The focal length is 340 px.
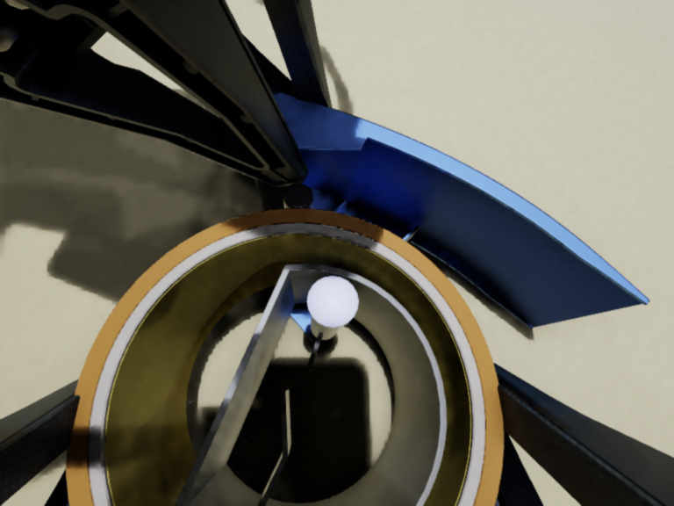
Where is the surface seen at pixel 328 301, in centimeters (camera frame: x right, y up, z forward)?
(-0.2, -1.3, 9.0)

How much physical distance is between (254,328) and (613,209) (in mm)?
183

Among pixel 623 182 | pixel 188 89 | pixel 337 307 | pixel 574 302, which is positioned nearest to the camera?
pixel 188 89

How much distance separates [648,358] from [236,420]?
170 millimetres

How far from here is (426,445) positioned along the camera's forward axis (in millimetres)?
92

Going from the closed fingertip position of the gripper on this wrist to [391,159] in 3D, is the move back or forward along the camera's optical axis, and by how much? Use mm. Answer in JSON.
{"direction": "forward", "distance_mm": 26}

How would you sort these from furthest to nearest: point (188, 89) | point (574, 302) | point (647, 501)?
point (574, 302) → point (188, 89) → point (647, 501)

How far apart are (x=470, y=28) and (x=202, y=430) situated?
0.829 ft

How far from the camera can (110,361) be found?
0.238 ft

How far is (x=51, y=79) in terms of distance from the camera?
0.252 feet

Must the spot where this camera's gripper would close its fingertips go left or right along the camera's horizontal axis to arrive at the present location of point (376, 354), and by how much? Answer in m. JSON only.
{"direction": "right", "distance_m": 0.027}

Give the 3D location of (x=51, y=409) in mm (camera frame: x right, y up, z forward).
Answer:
(-54, -30, 65)

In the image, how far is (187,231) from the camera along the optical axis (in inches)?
5.91

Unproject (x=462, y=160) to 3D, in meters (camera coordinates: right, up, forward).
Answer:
(0.064, 0.047, 0.175)

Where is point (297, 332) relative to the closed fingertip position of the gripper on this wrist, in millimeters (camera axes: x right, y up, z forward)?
(-6, 1, 44)

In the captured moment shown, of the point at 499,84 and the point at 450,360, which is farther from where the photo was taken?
the point at 499,84

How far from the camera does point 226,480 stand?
110mm

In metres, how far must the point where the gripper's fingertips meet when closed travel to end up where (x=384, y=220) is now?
0.09

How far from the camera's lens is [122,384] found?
2.97 inches

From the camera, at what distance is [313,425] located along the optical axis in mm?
129

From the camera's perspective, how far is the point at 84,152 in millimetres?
159

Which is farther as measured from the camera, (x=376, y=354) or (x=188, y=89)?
(x=376, y=354)

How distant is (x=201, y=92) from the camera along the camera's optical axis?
2.79 inches

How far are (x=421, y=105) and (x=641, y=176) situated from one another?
0.398 ft

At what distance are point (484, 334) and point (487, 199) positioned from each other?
0.204 feet

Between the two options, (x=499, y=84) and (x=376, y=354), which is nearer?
(x=376, y=354)

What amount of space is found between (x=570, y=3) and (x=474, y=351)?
26.4 cm
